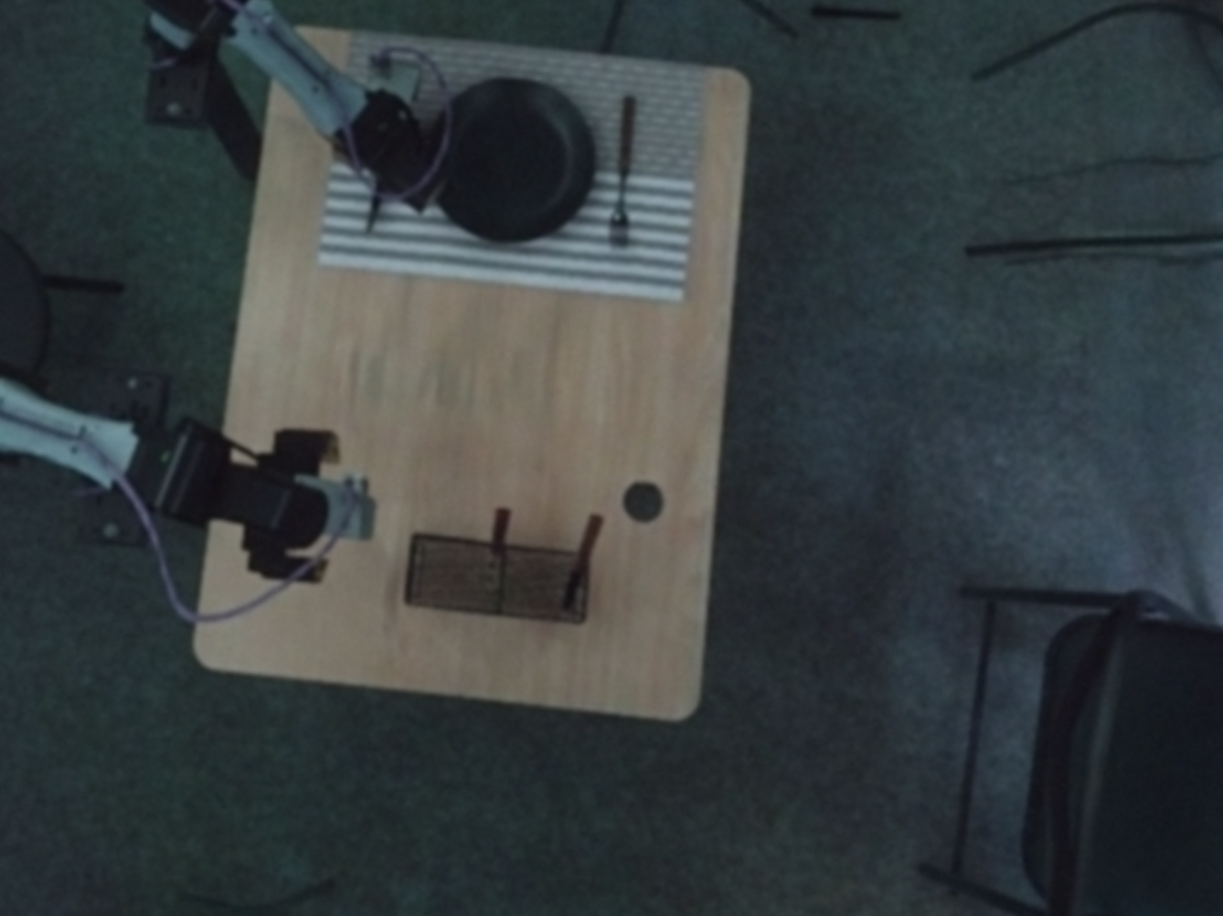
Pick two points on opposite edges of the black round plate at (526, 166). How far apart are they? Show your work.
Physical span ≈ 20.8 cm
Edges: (501, 242), (535, 81)
Span in pixels = √((535 − 501)² + (242 − 81)²) = 165 px
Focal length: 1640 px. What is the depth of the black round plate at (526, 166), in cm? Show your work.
Depth = focal length × physical span ÷ span in pixels = 1640 × 20.8 ÷ 165 = 206.7 cm
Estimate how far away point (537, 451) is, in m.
1.974
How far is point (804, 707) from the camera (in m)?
2.494
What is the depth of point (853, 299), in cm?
261.2
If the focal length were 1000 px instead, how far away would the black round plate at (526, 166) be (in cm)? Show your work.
Depth = focal length × physical span ÷ span in pixels = 1000 × 20.8 ÷ 165 = 126.1 cm
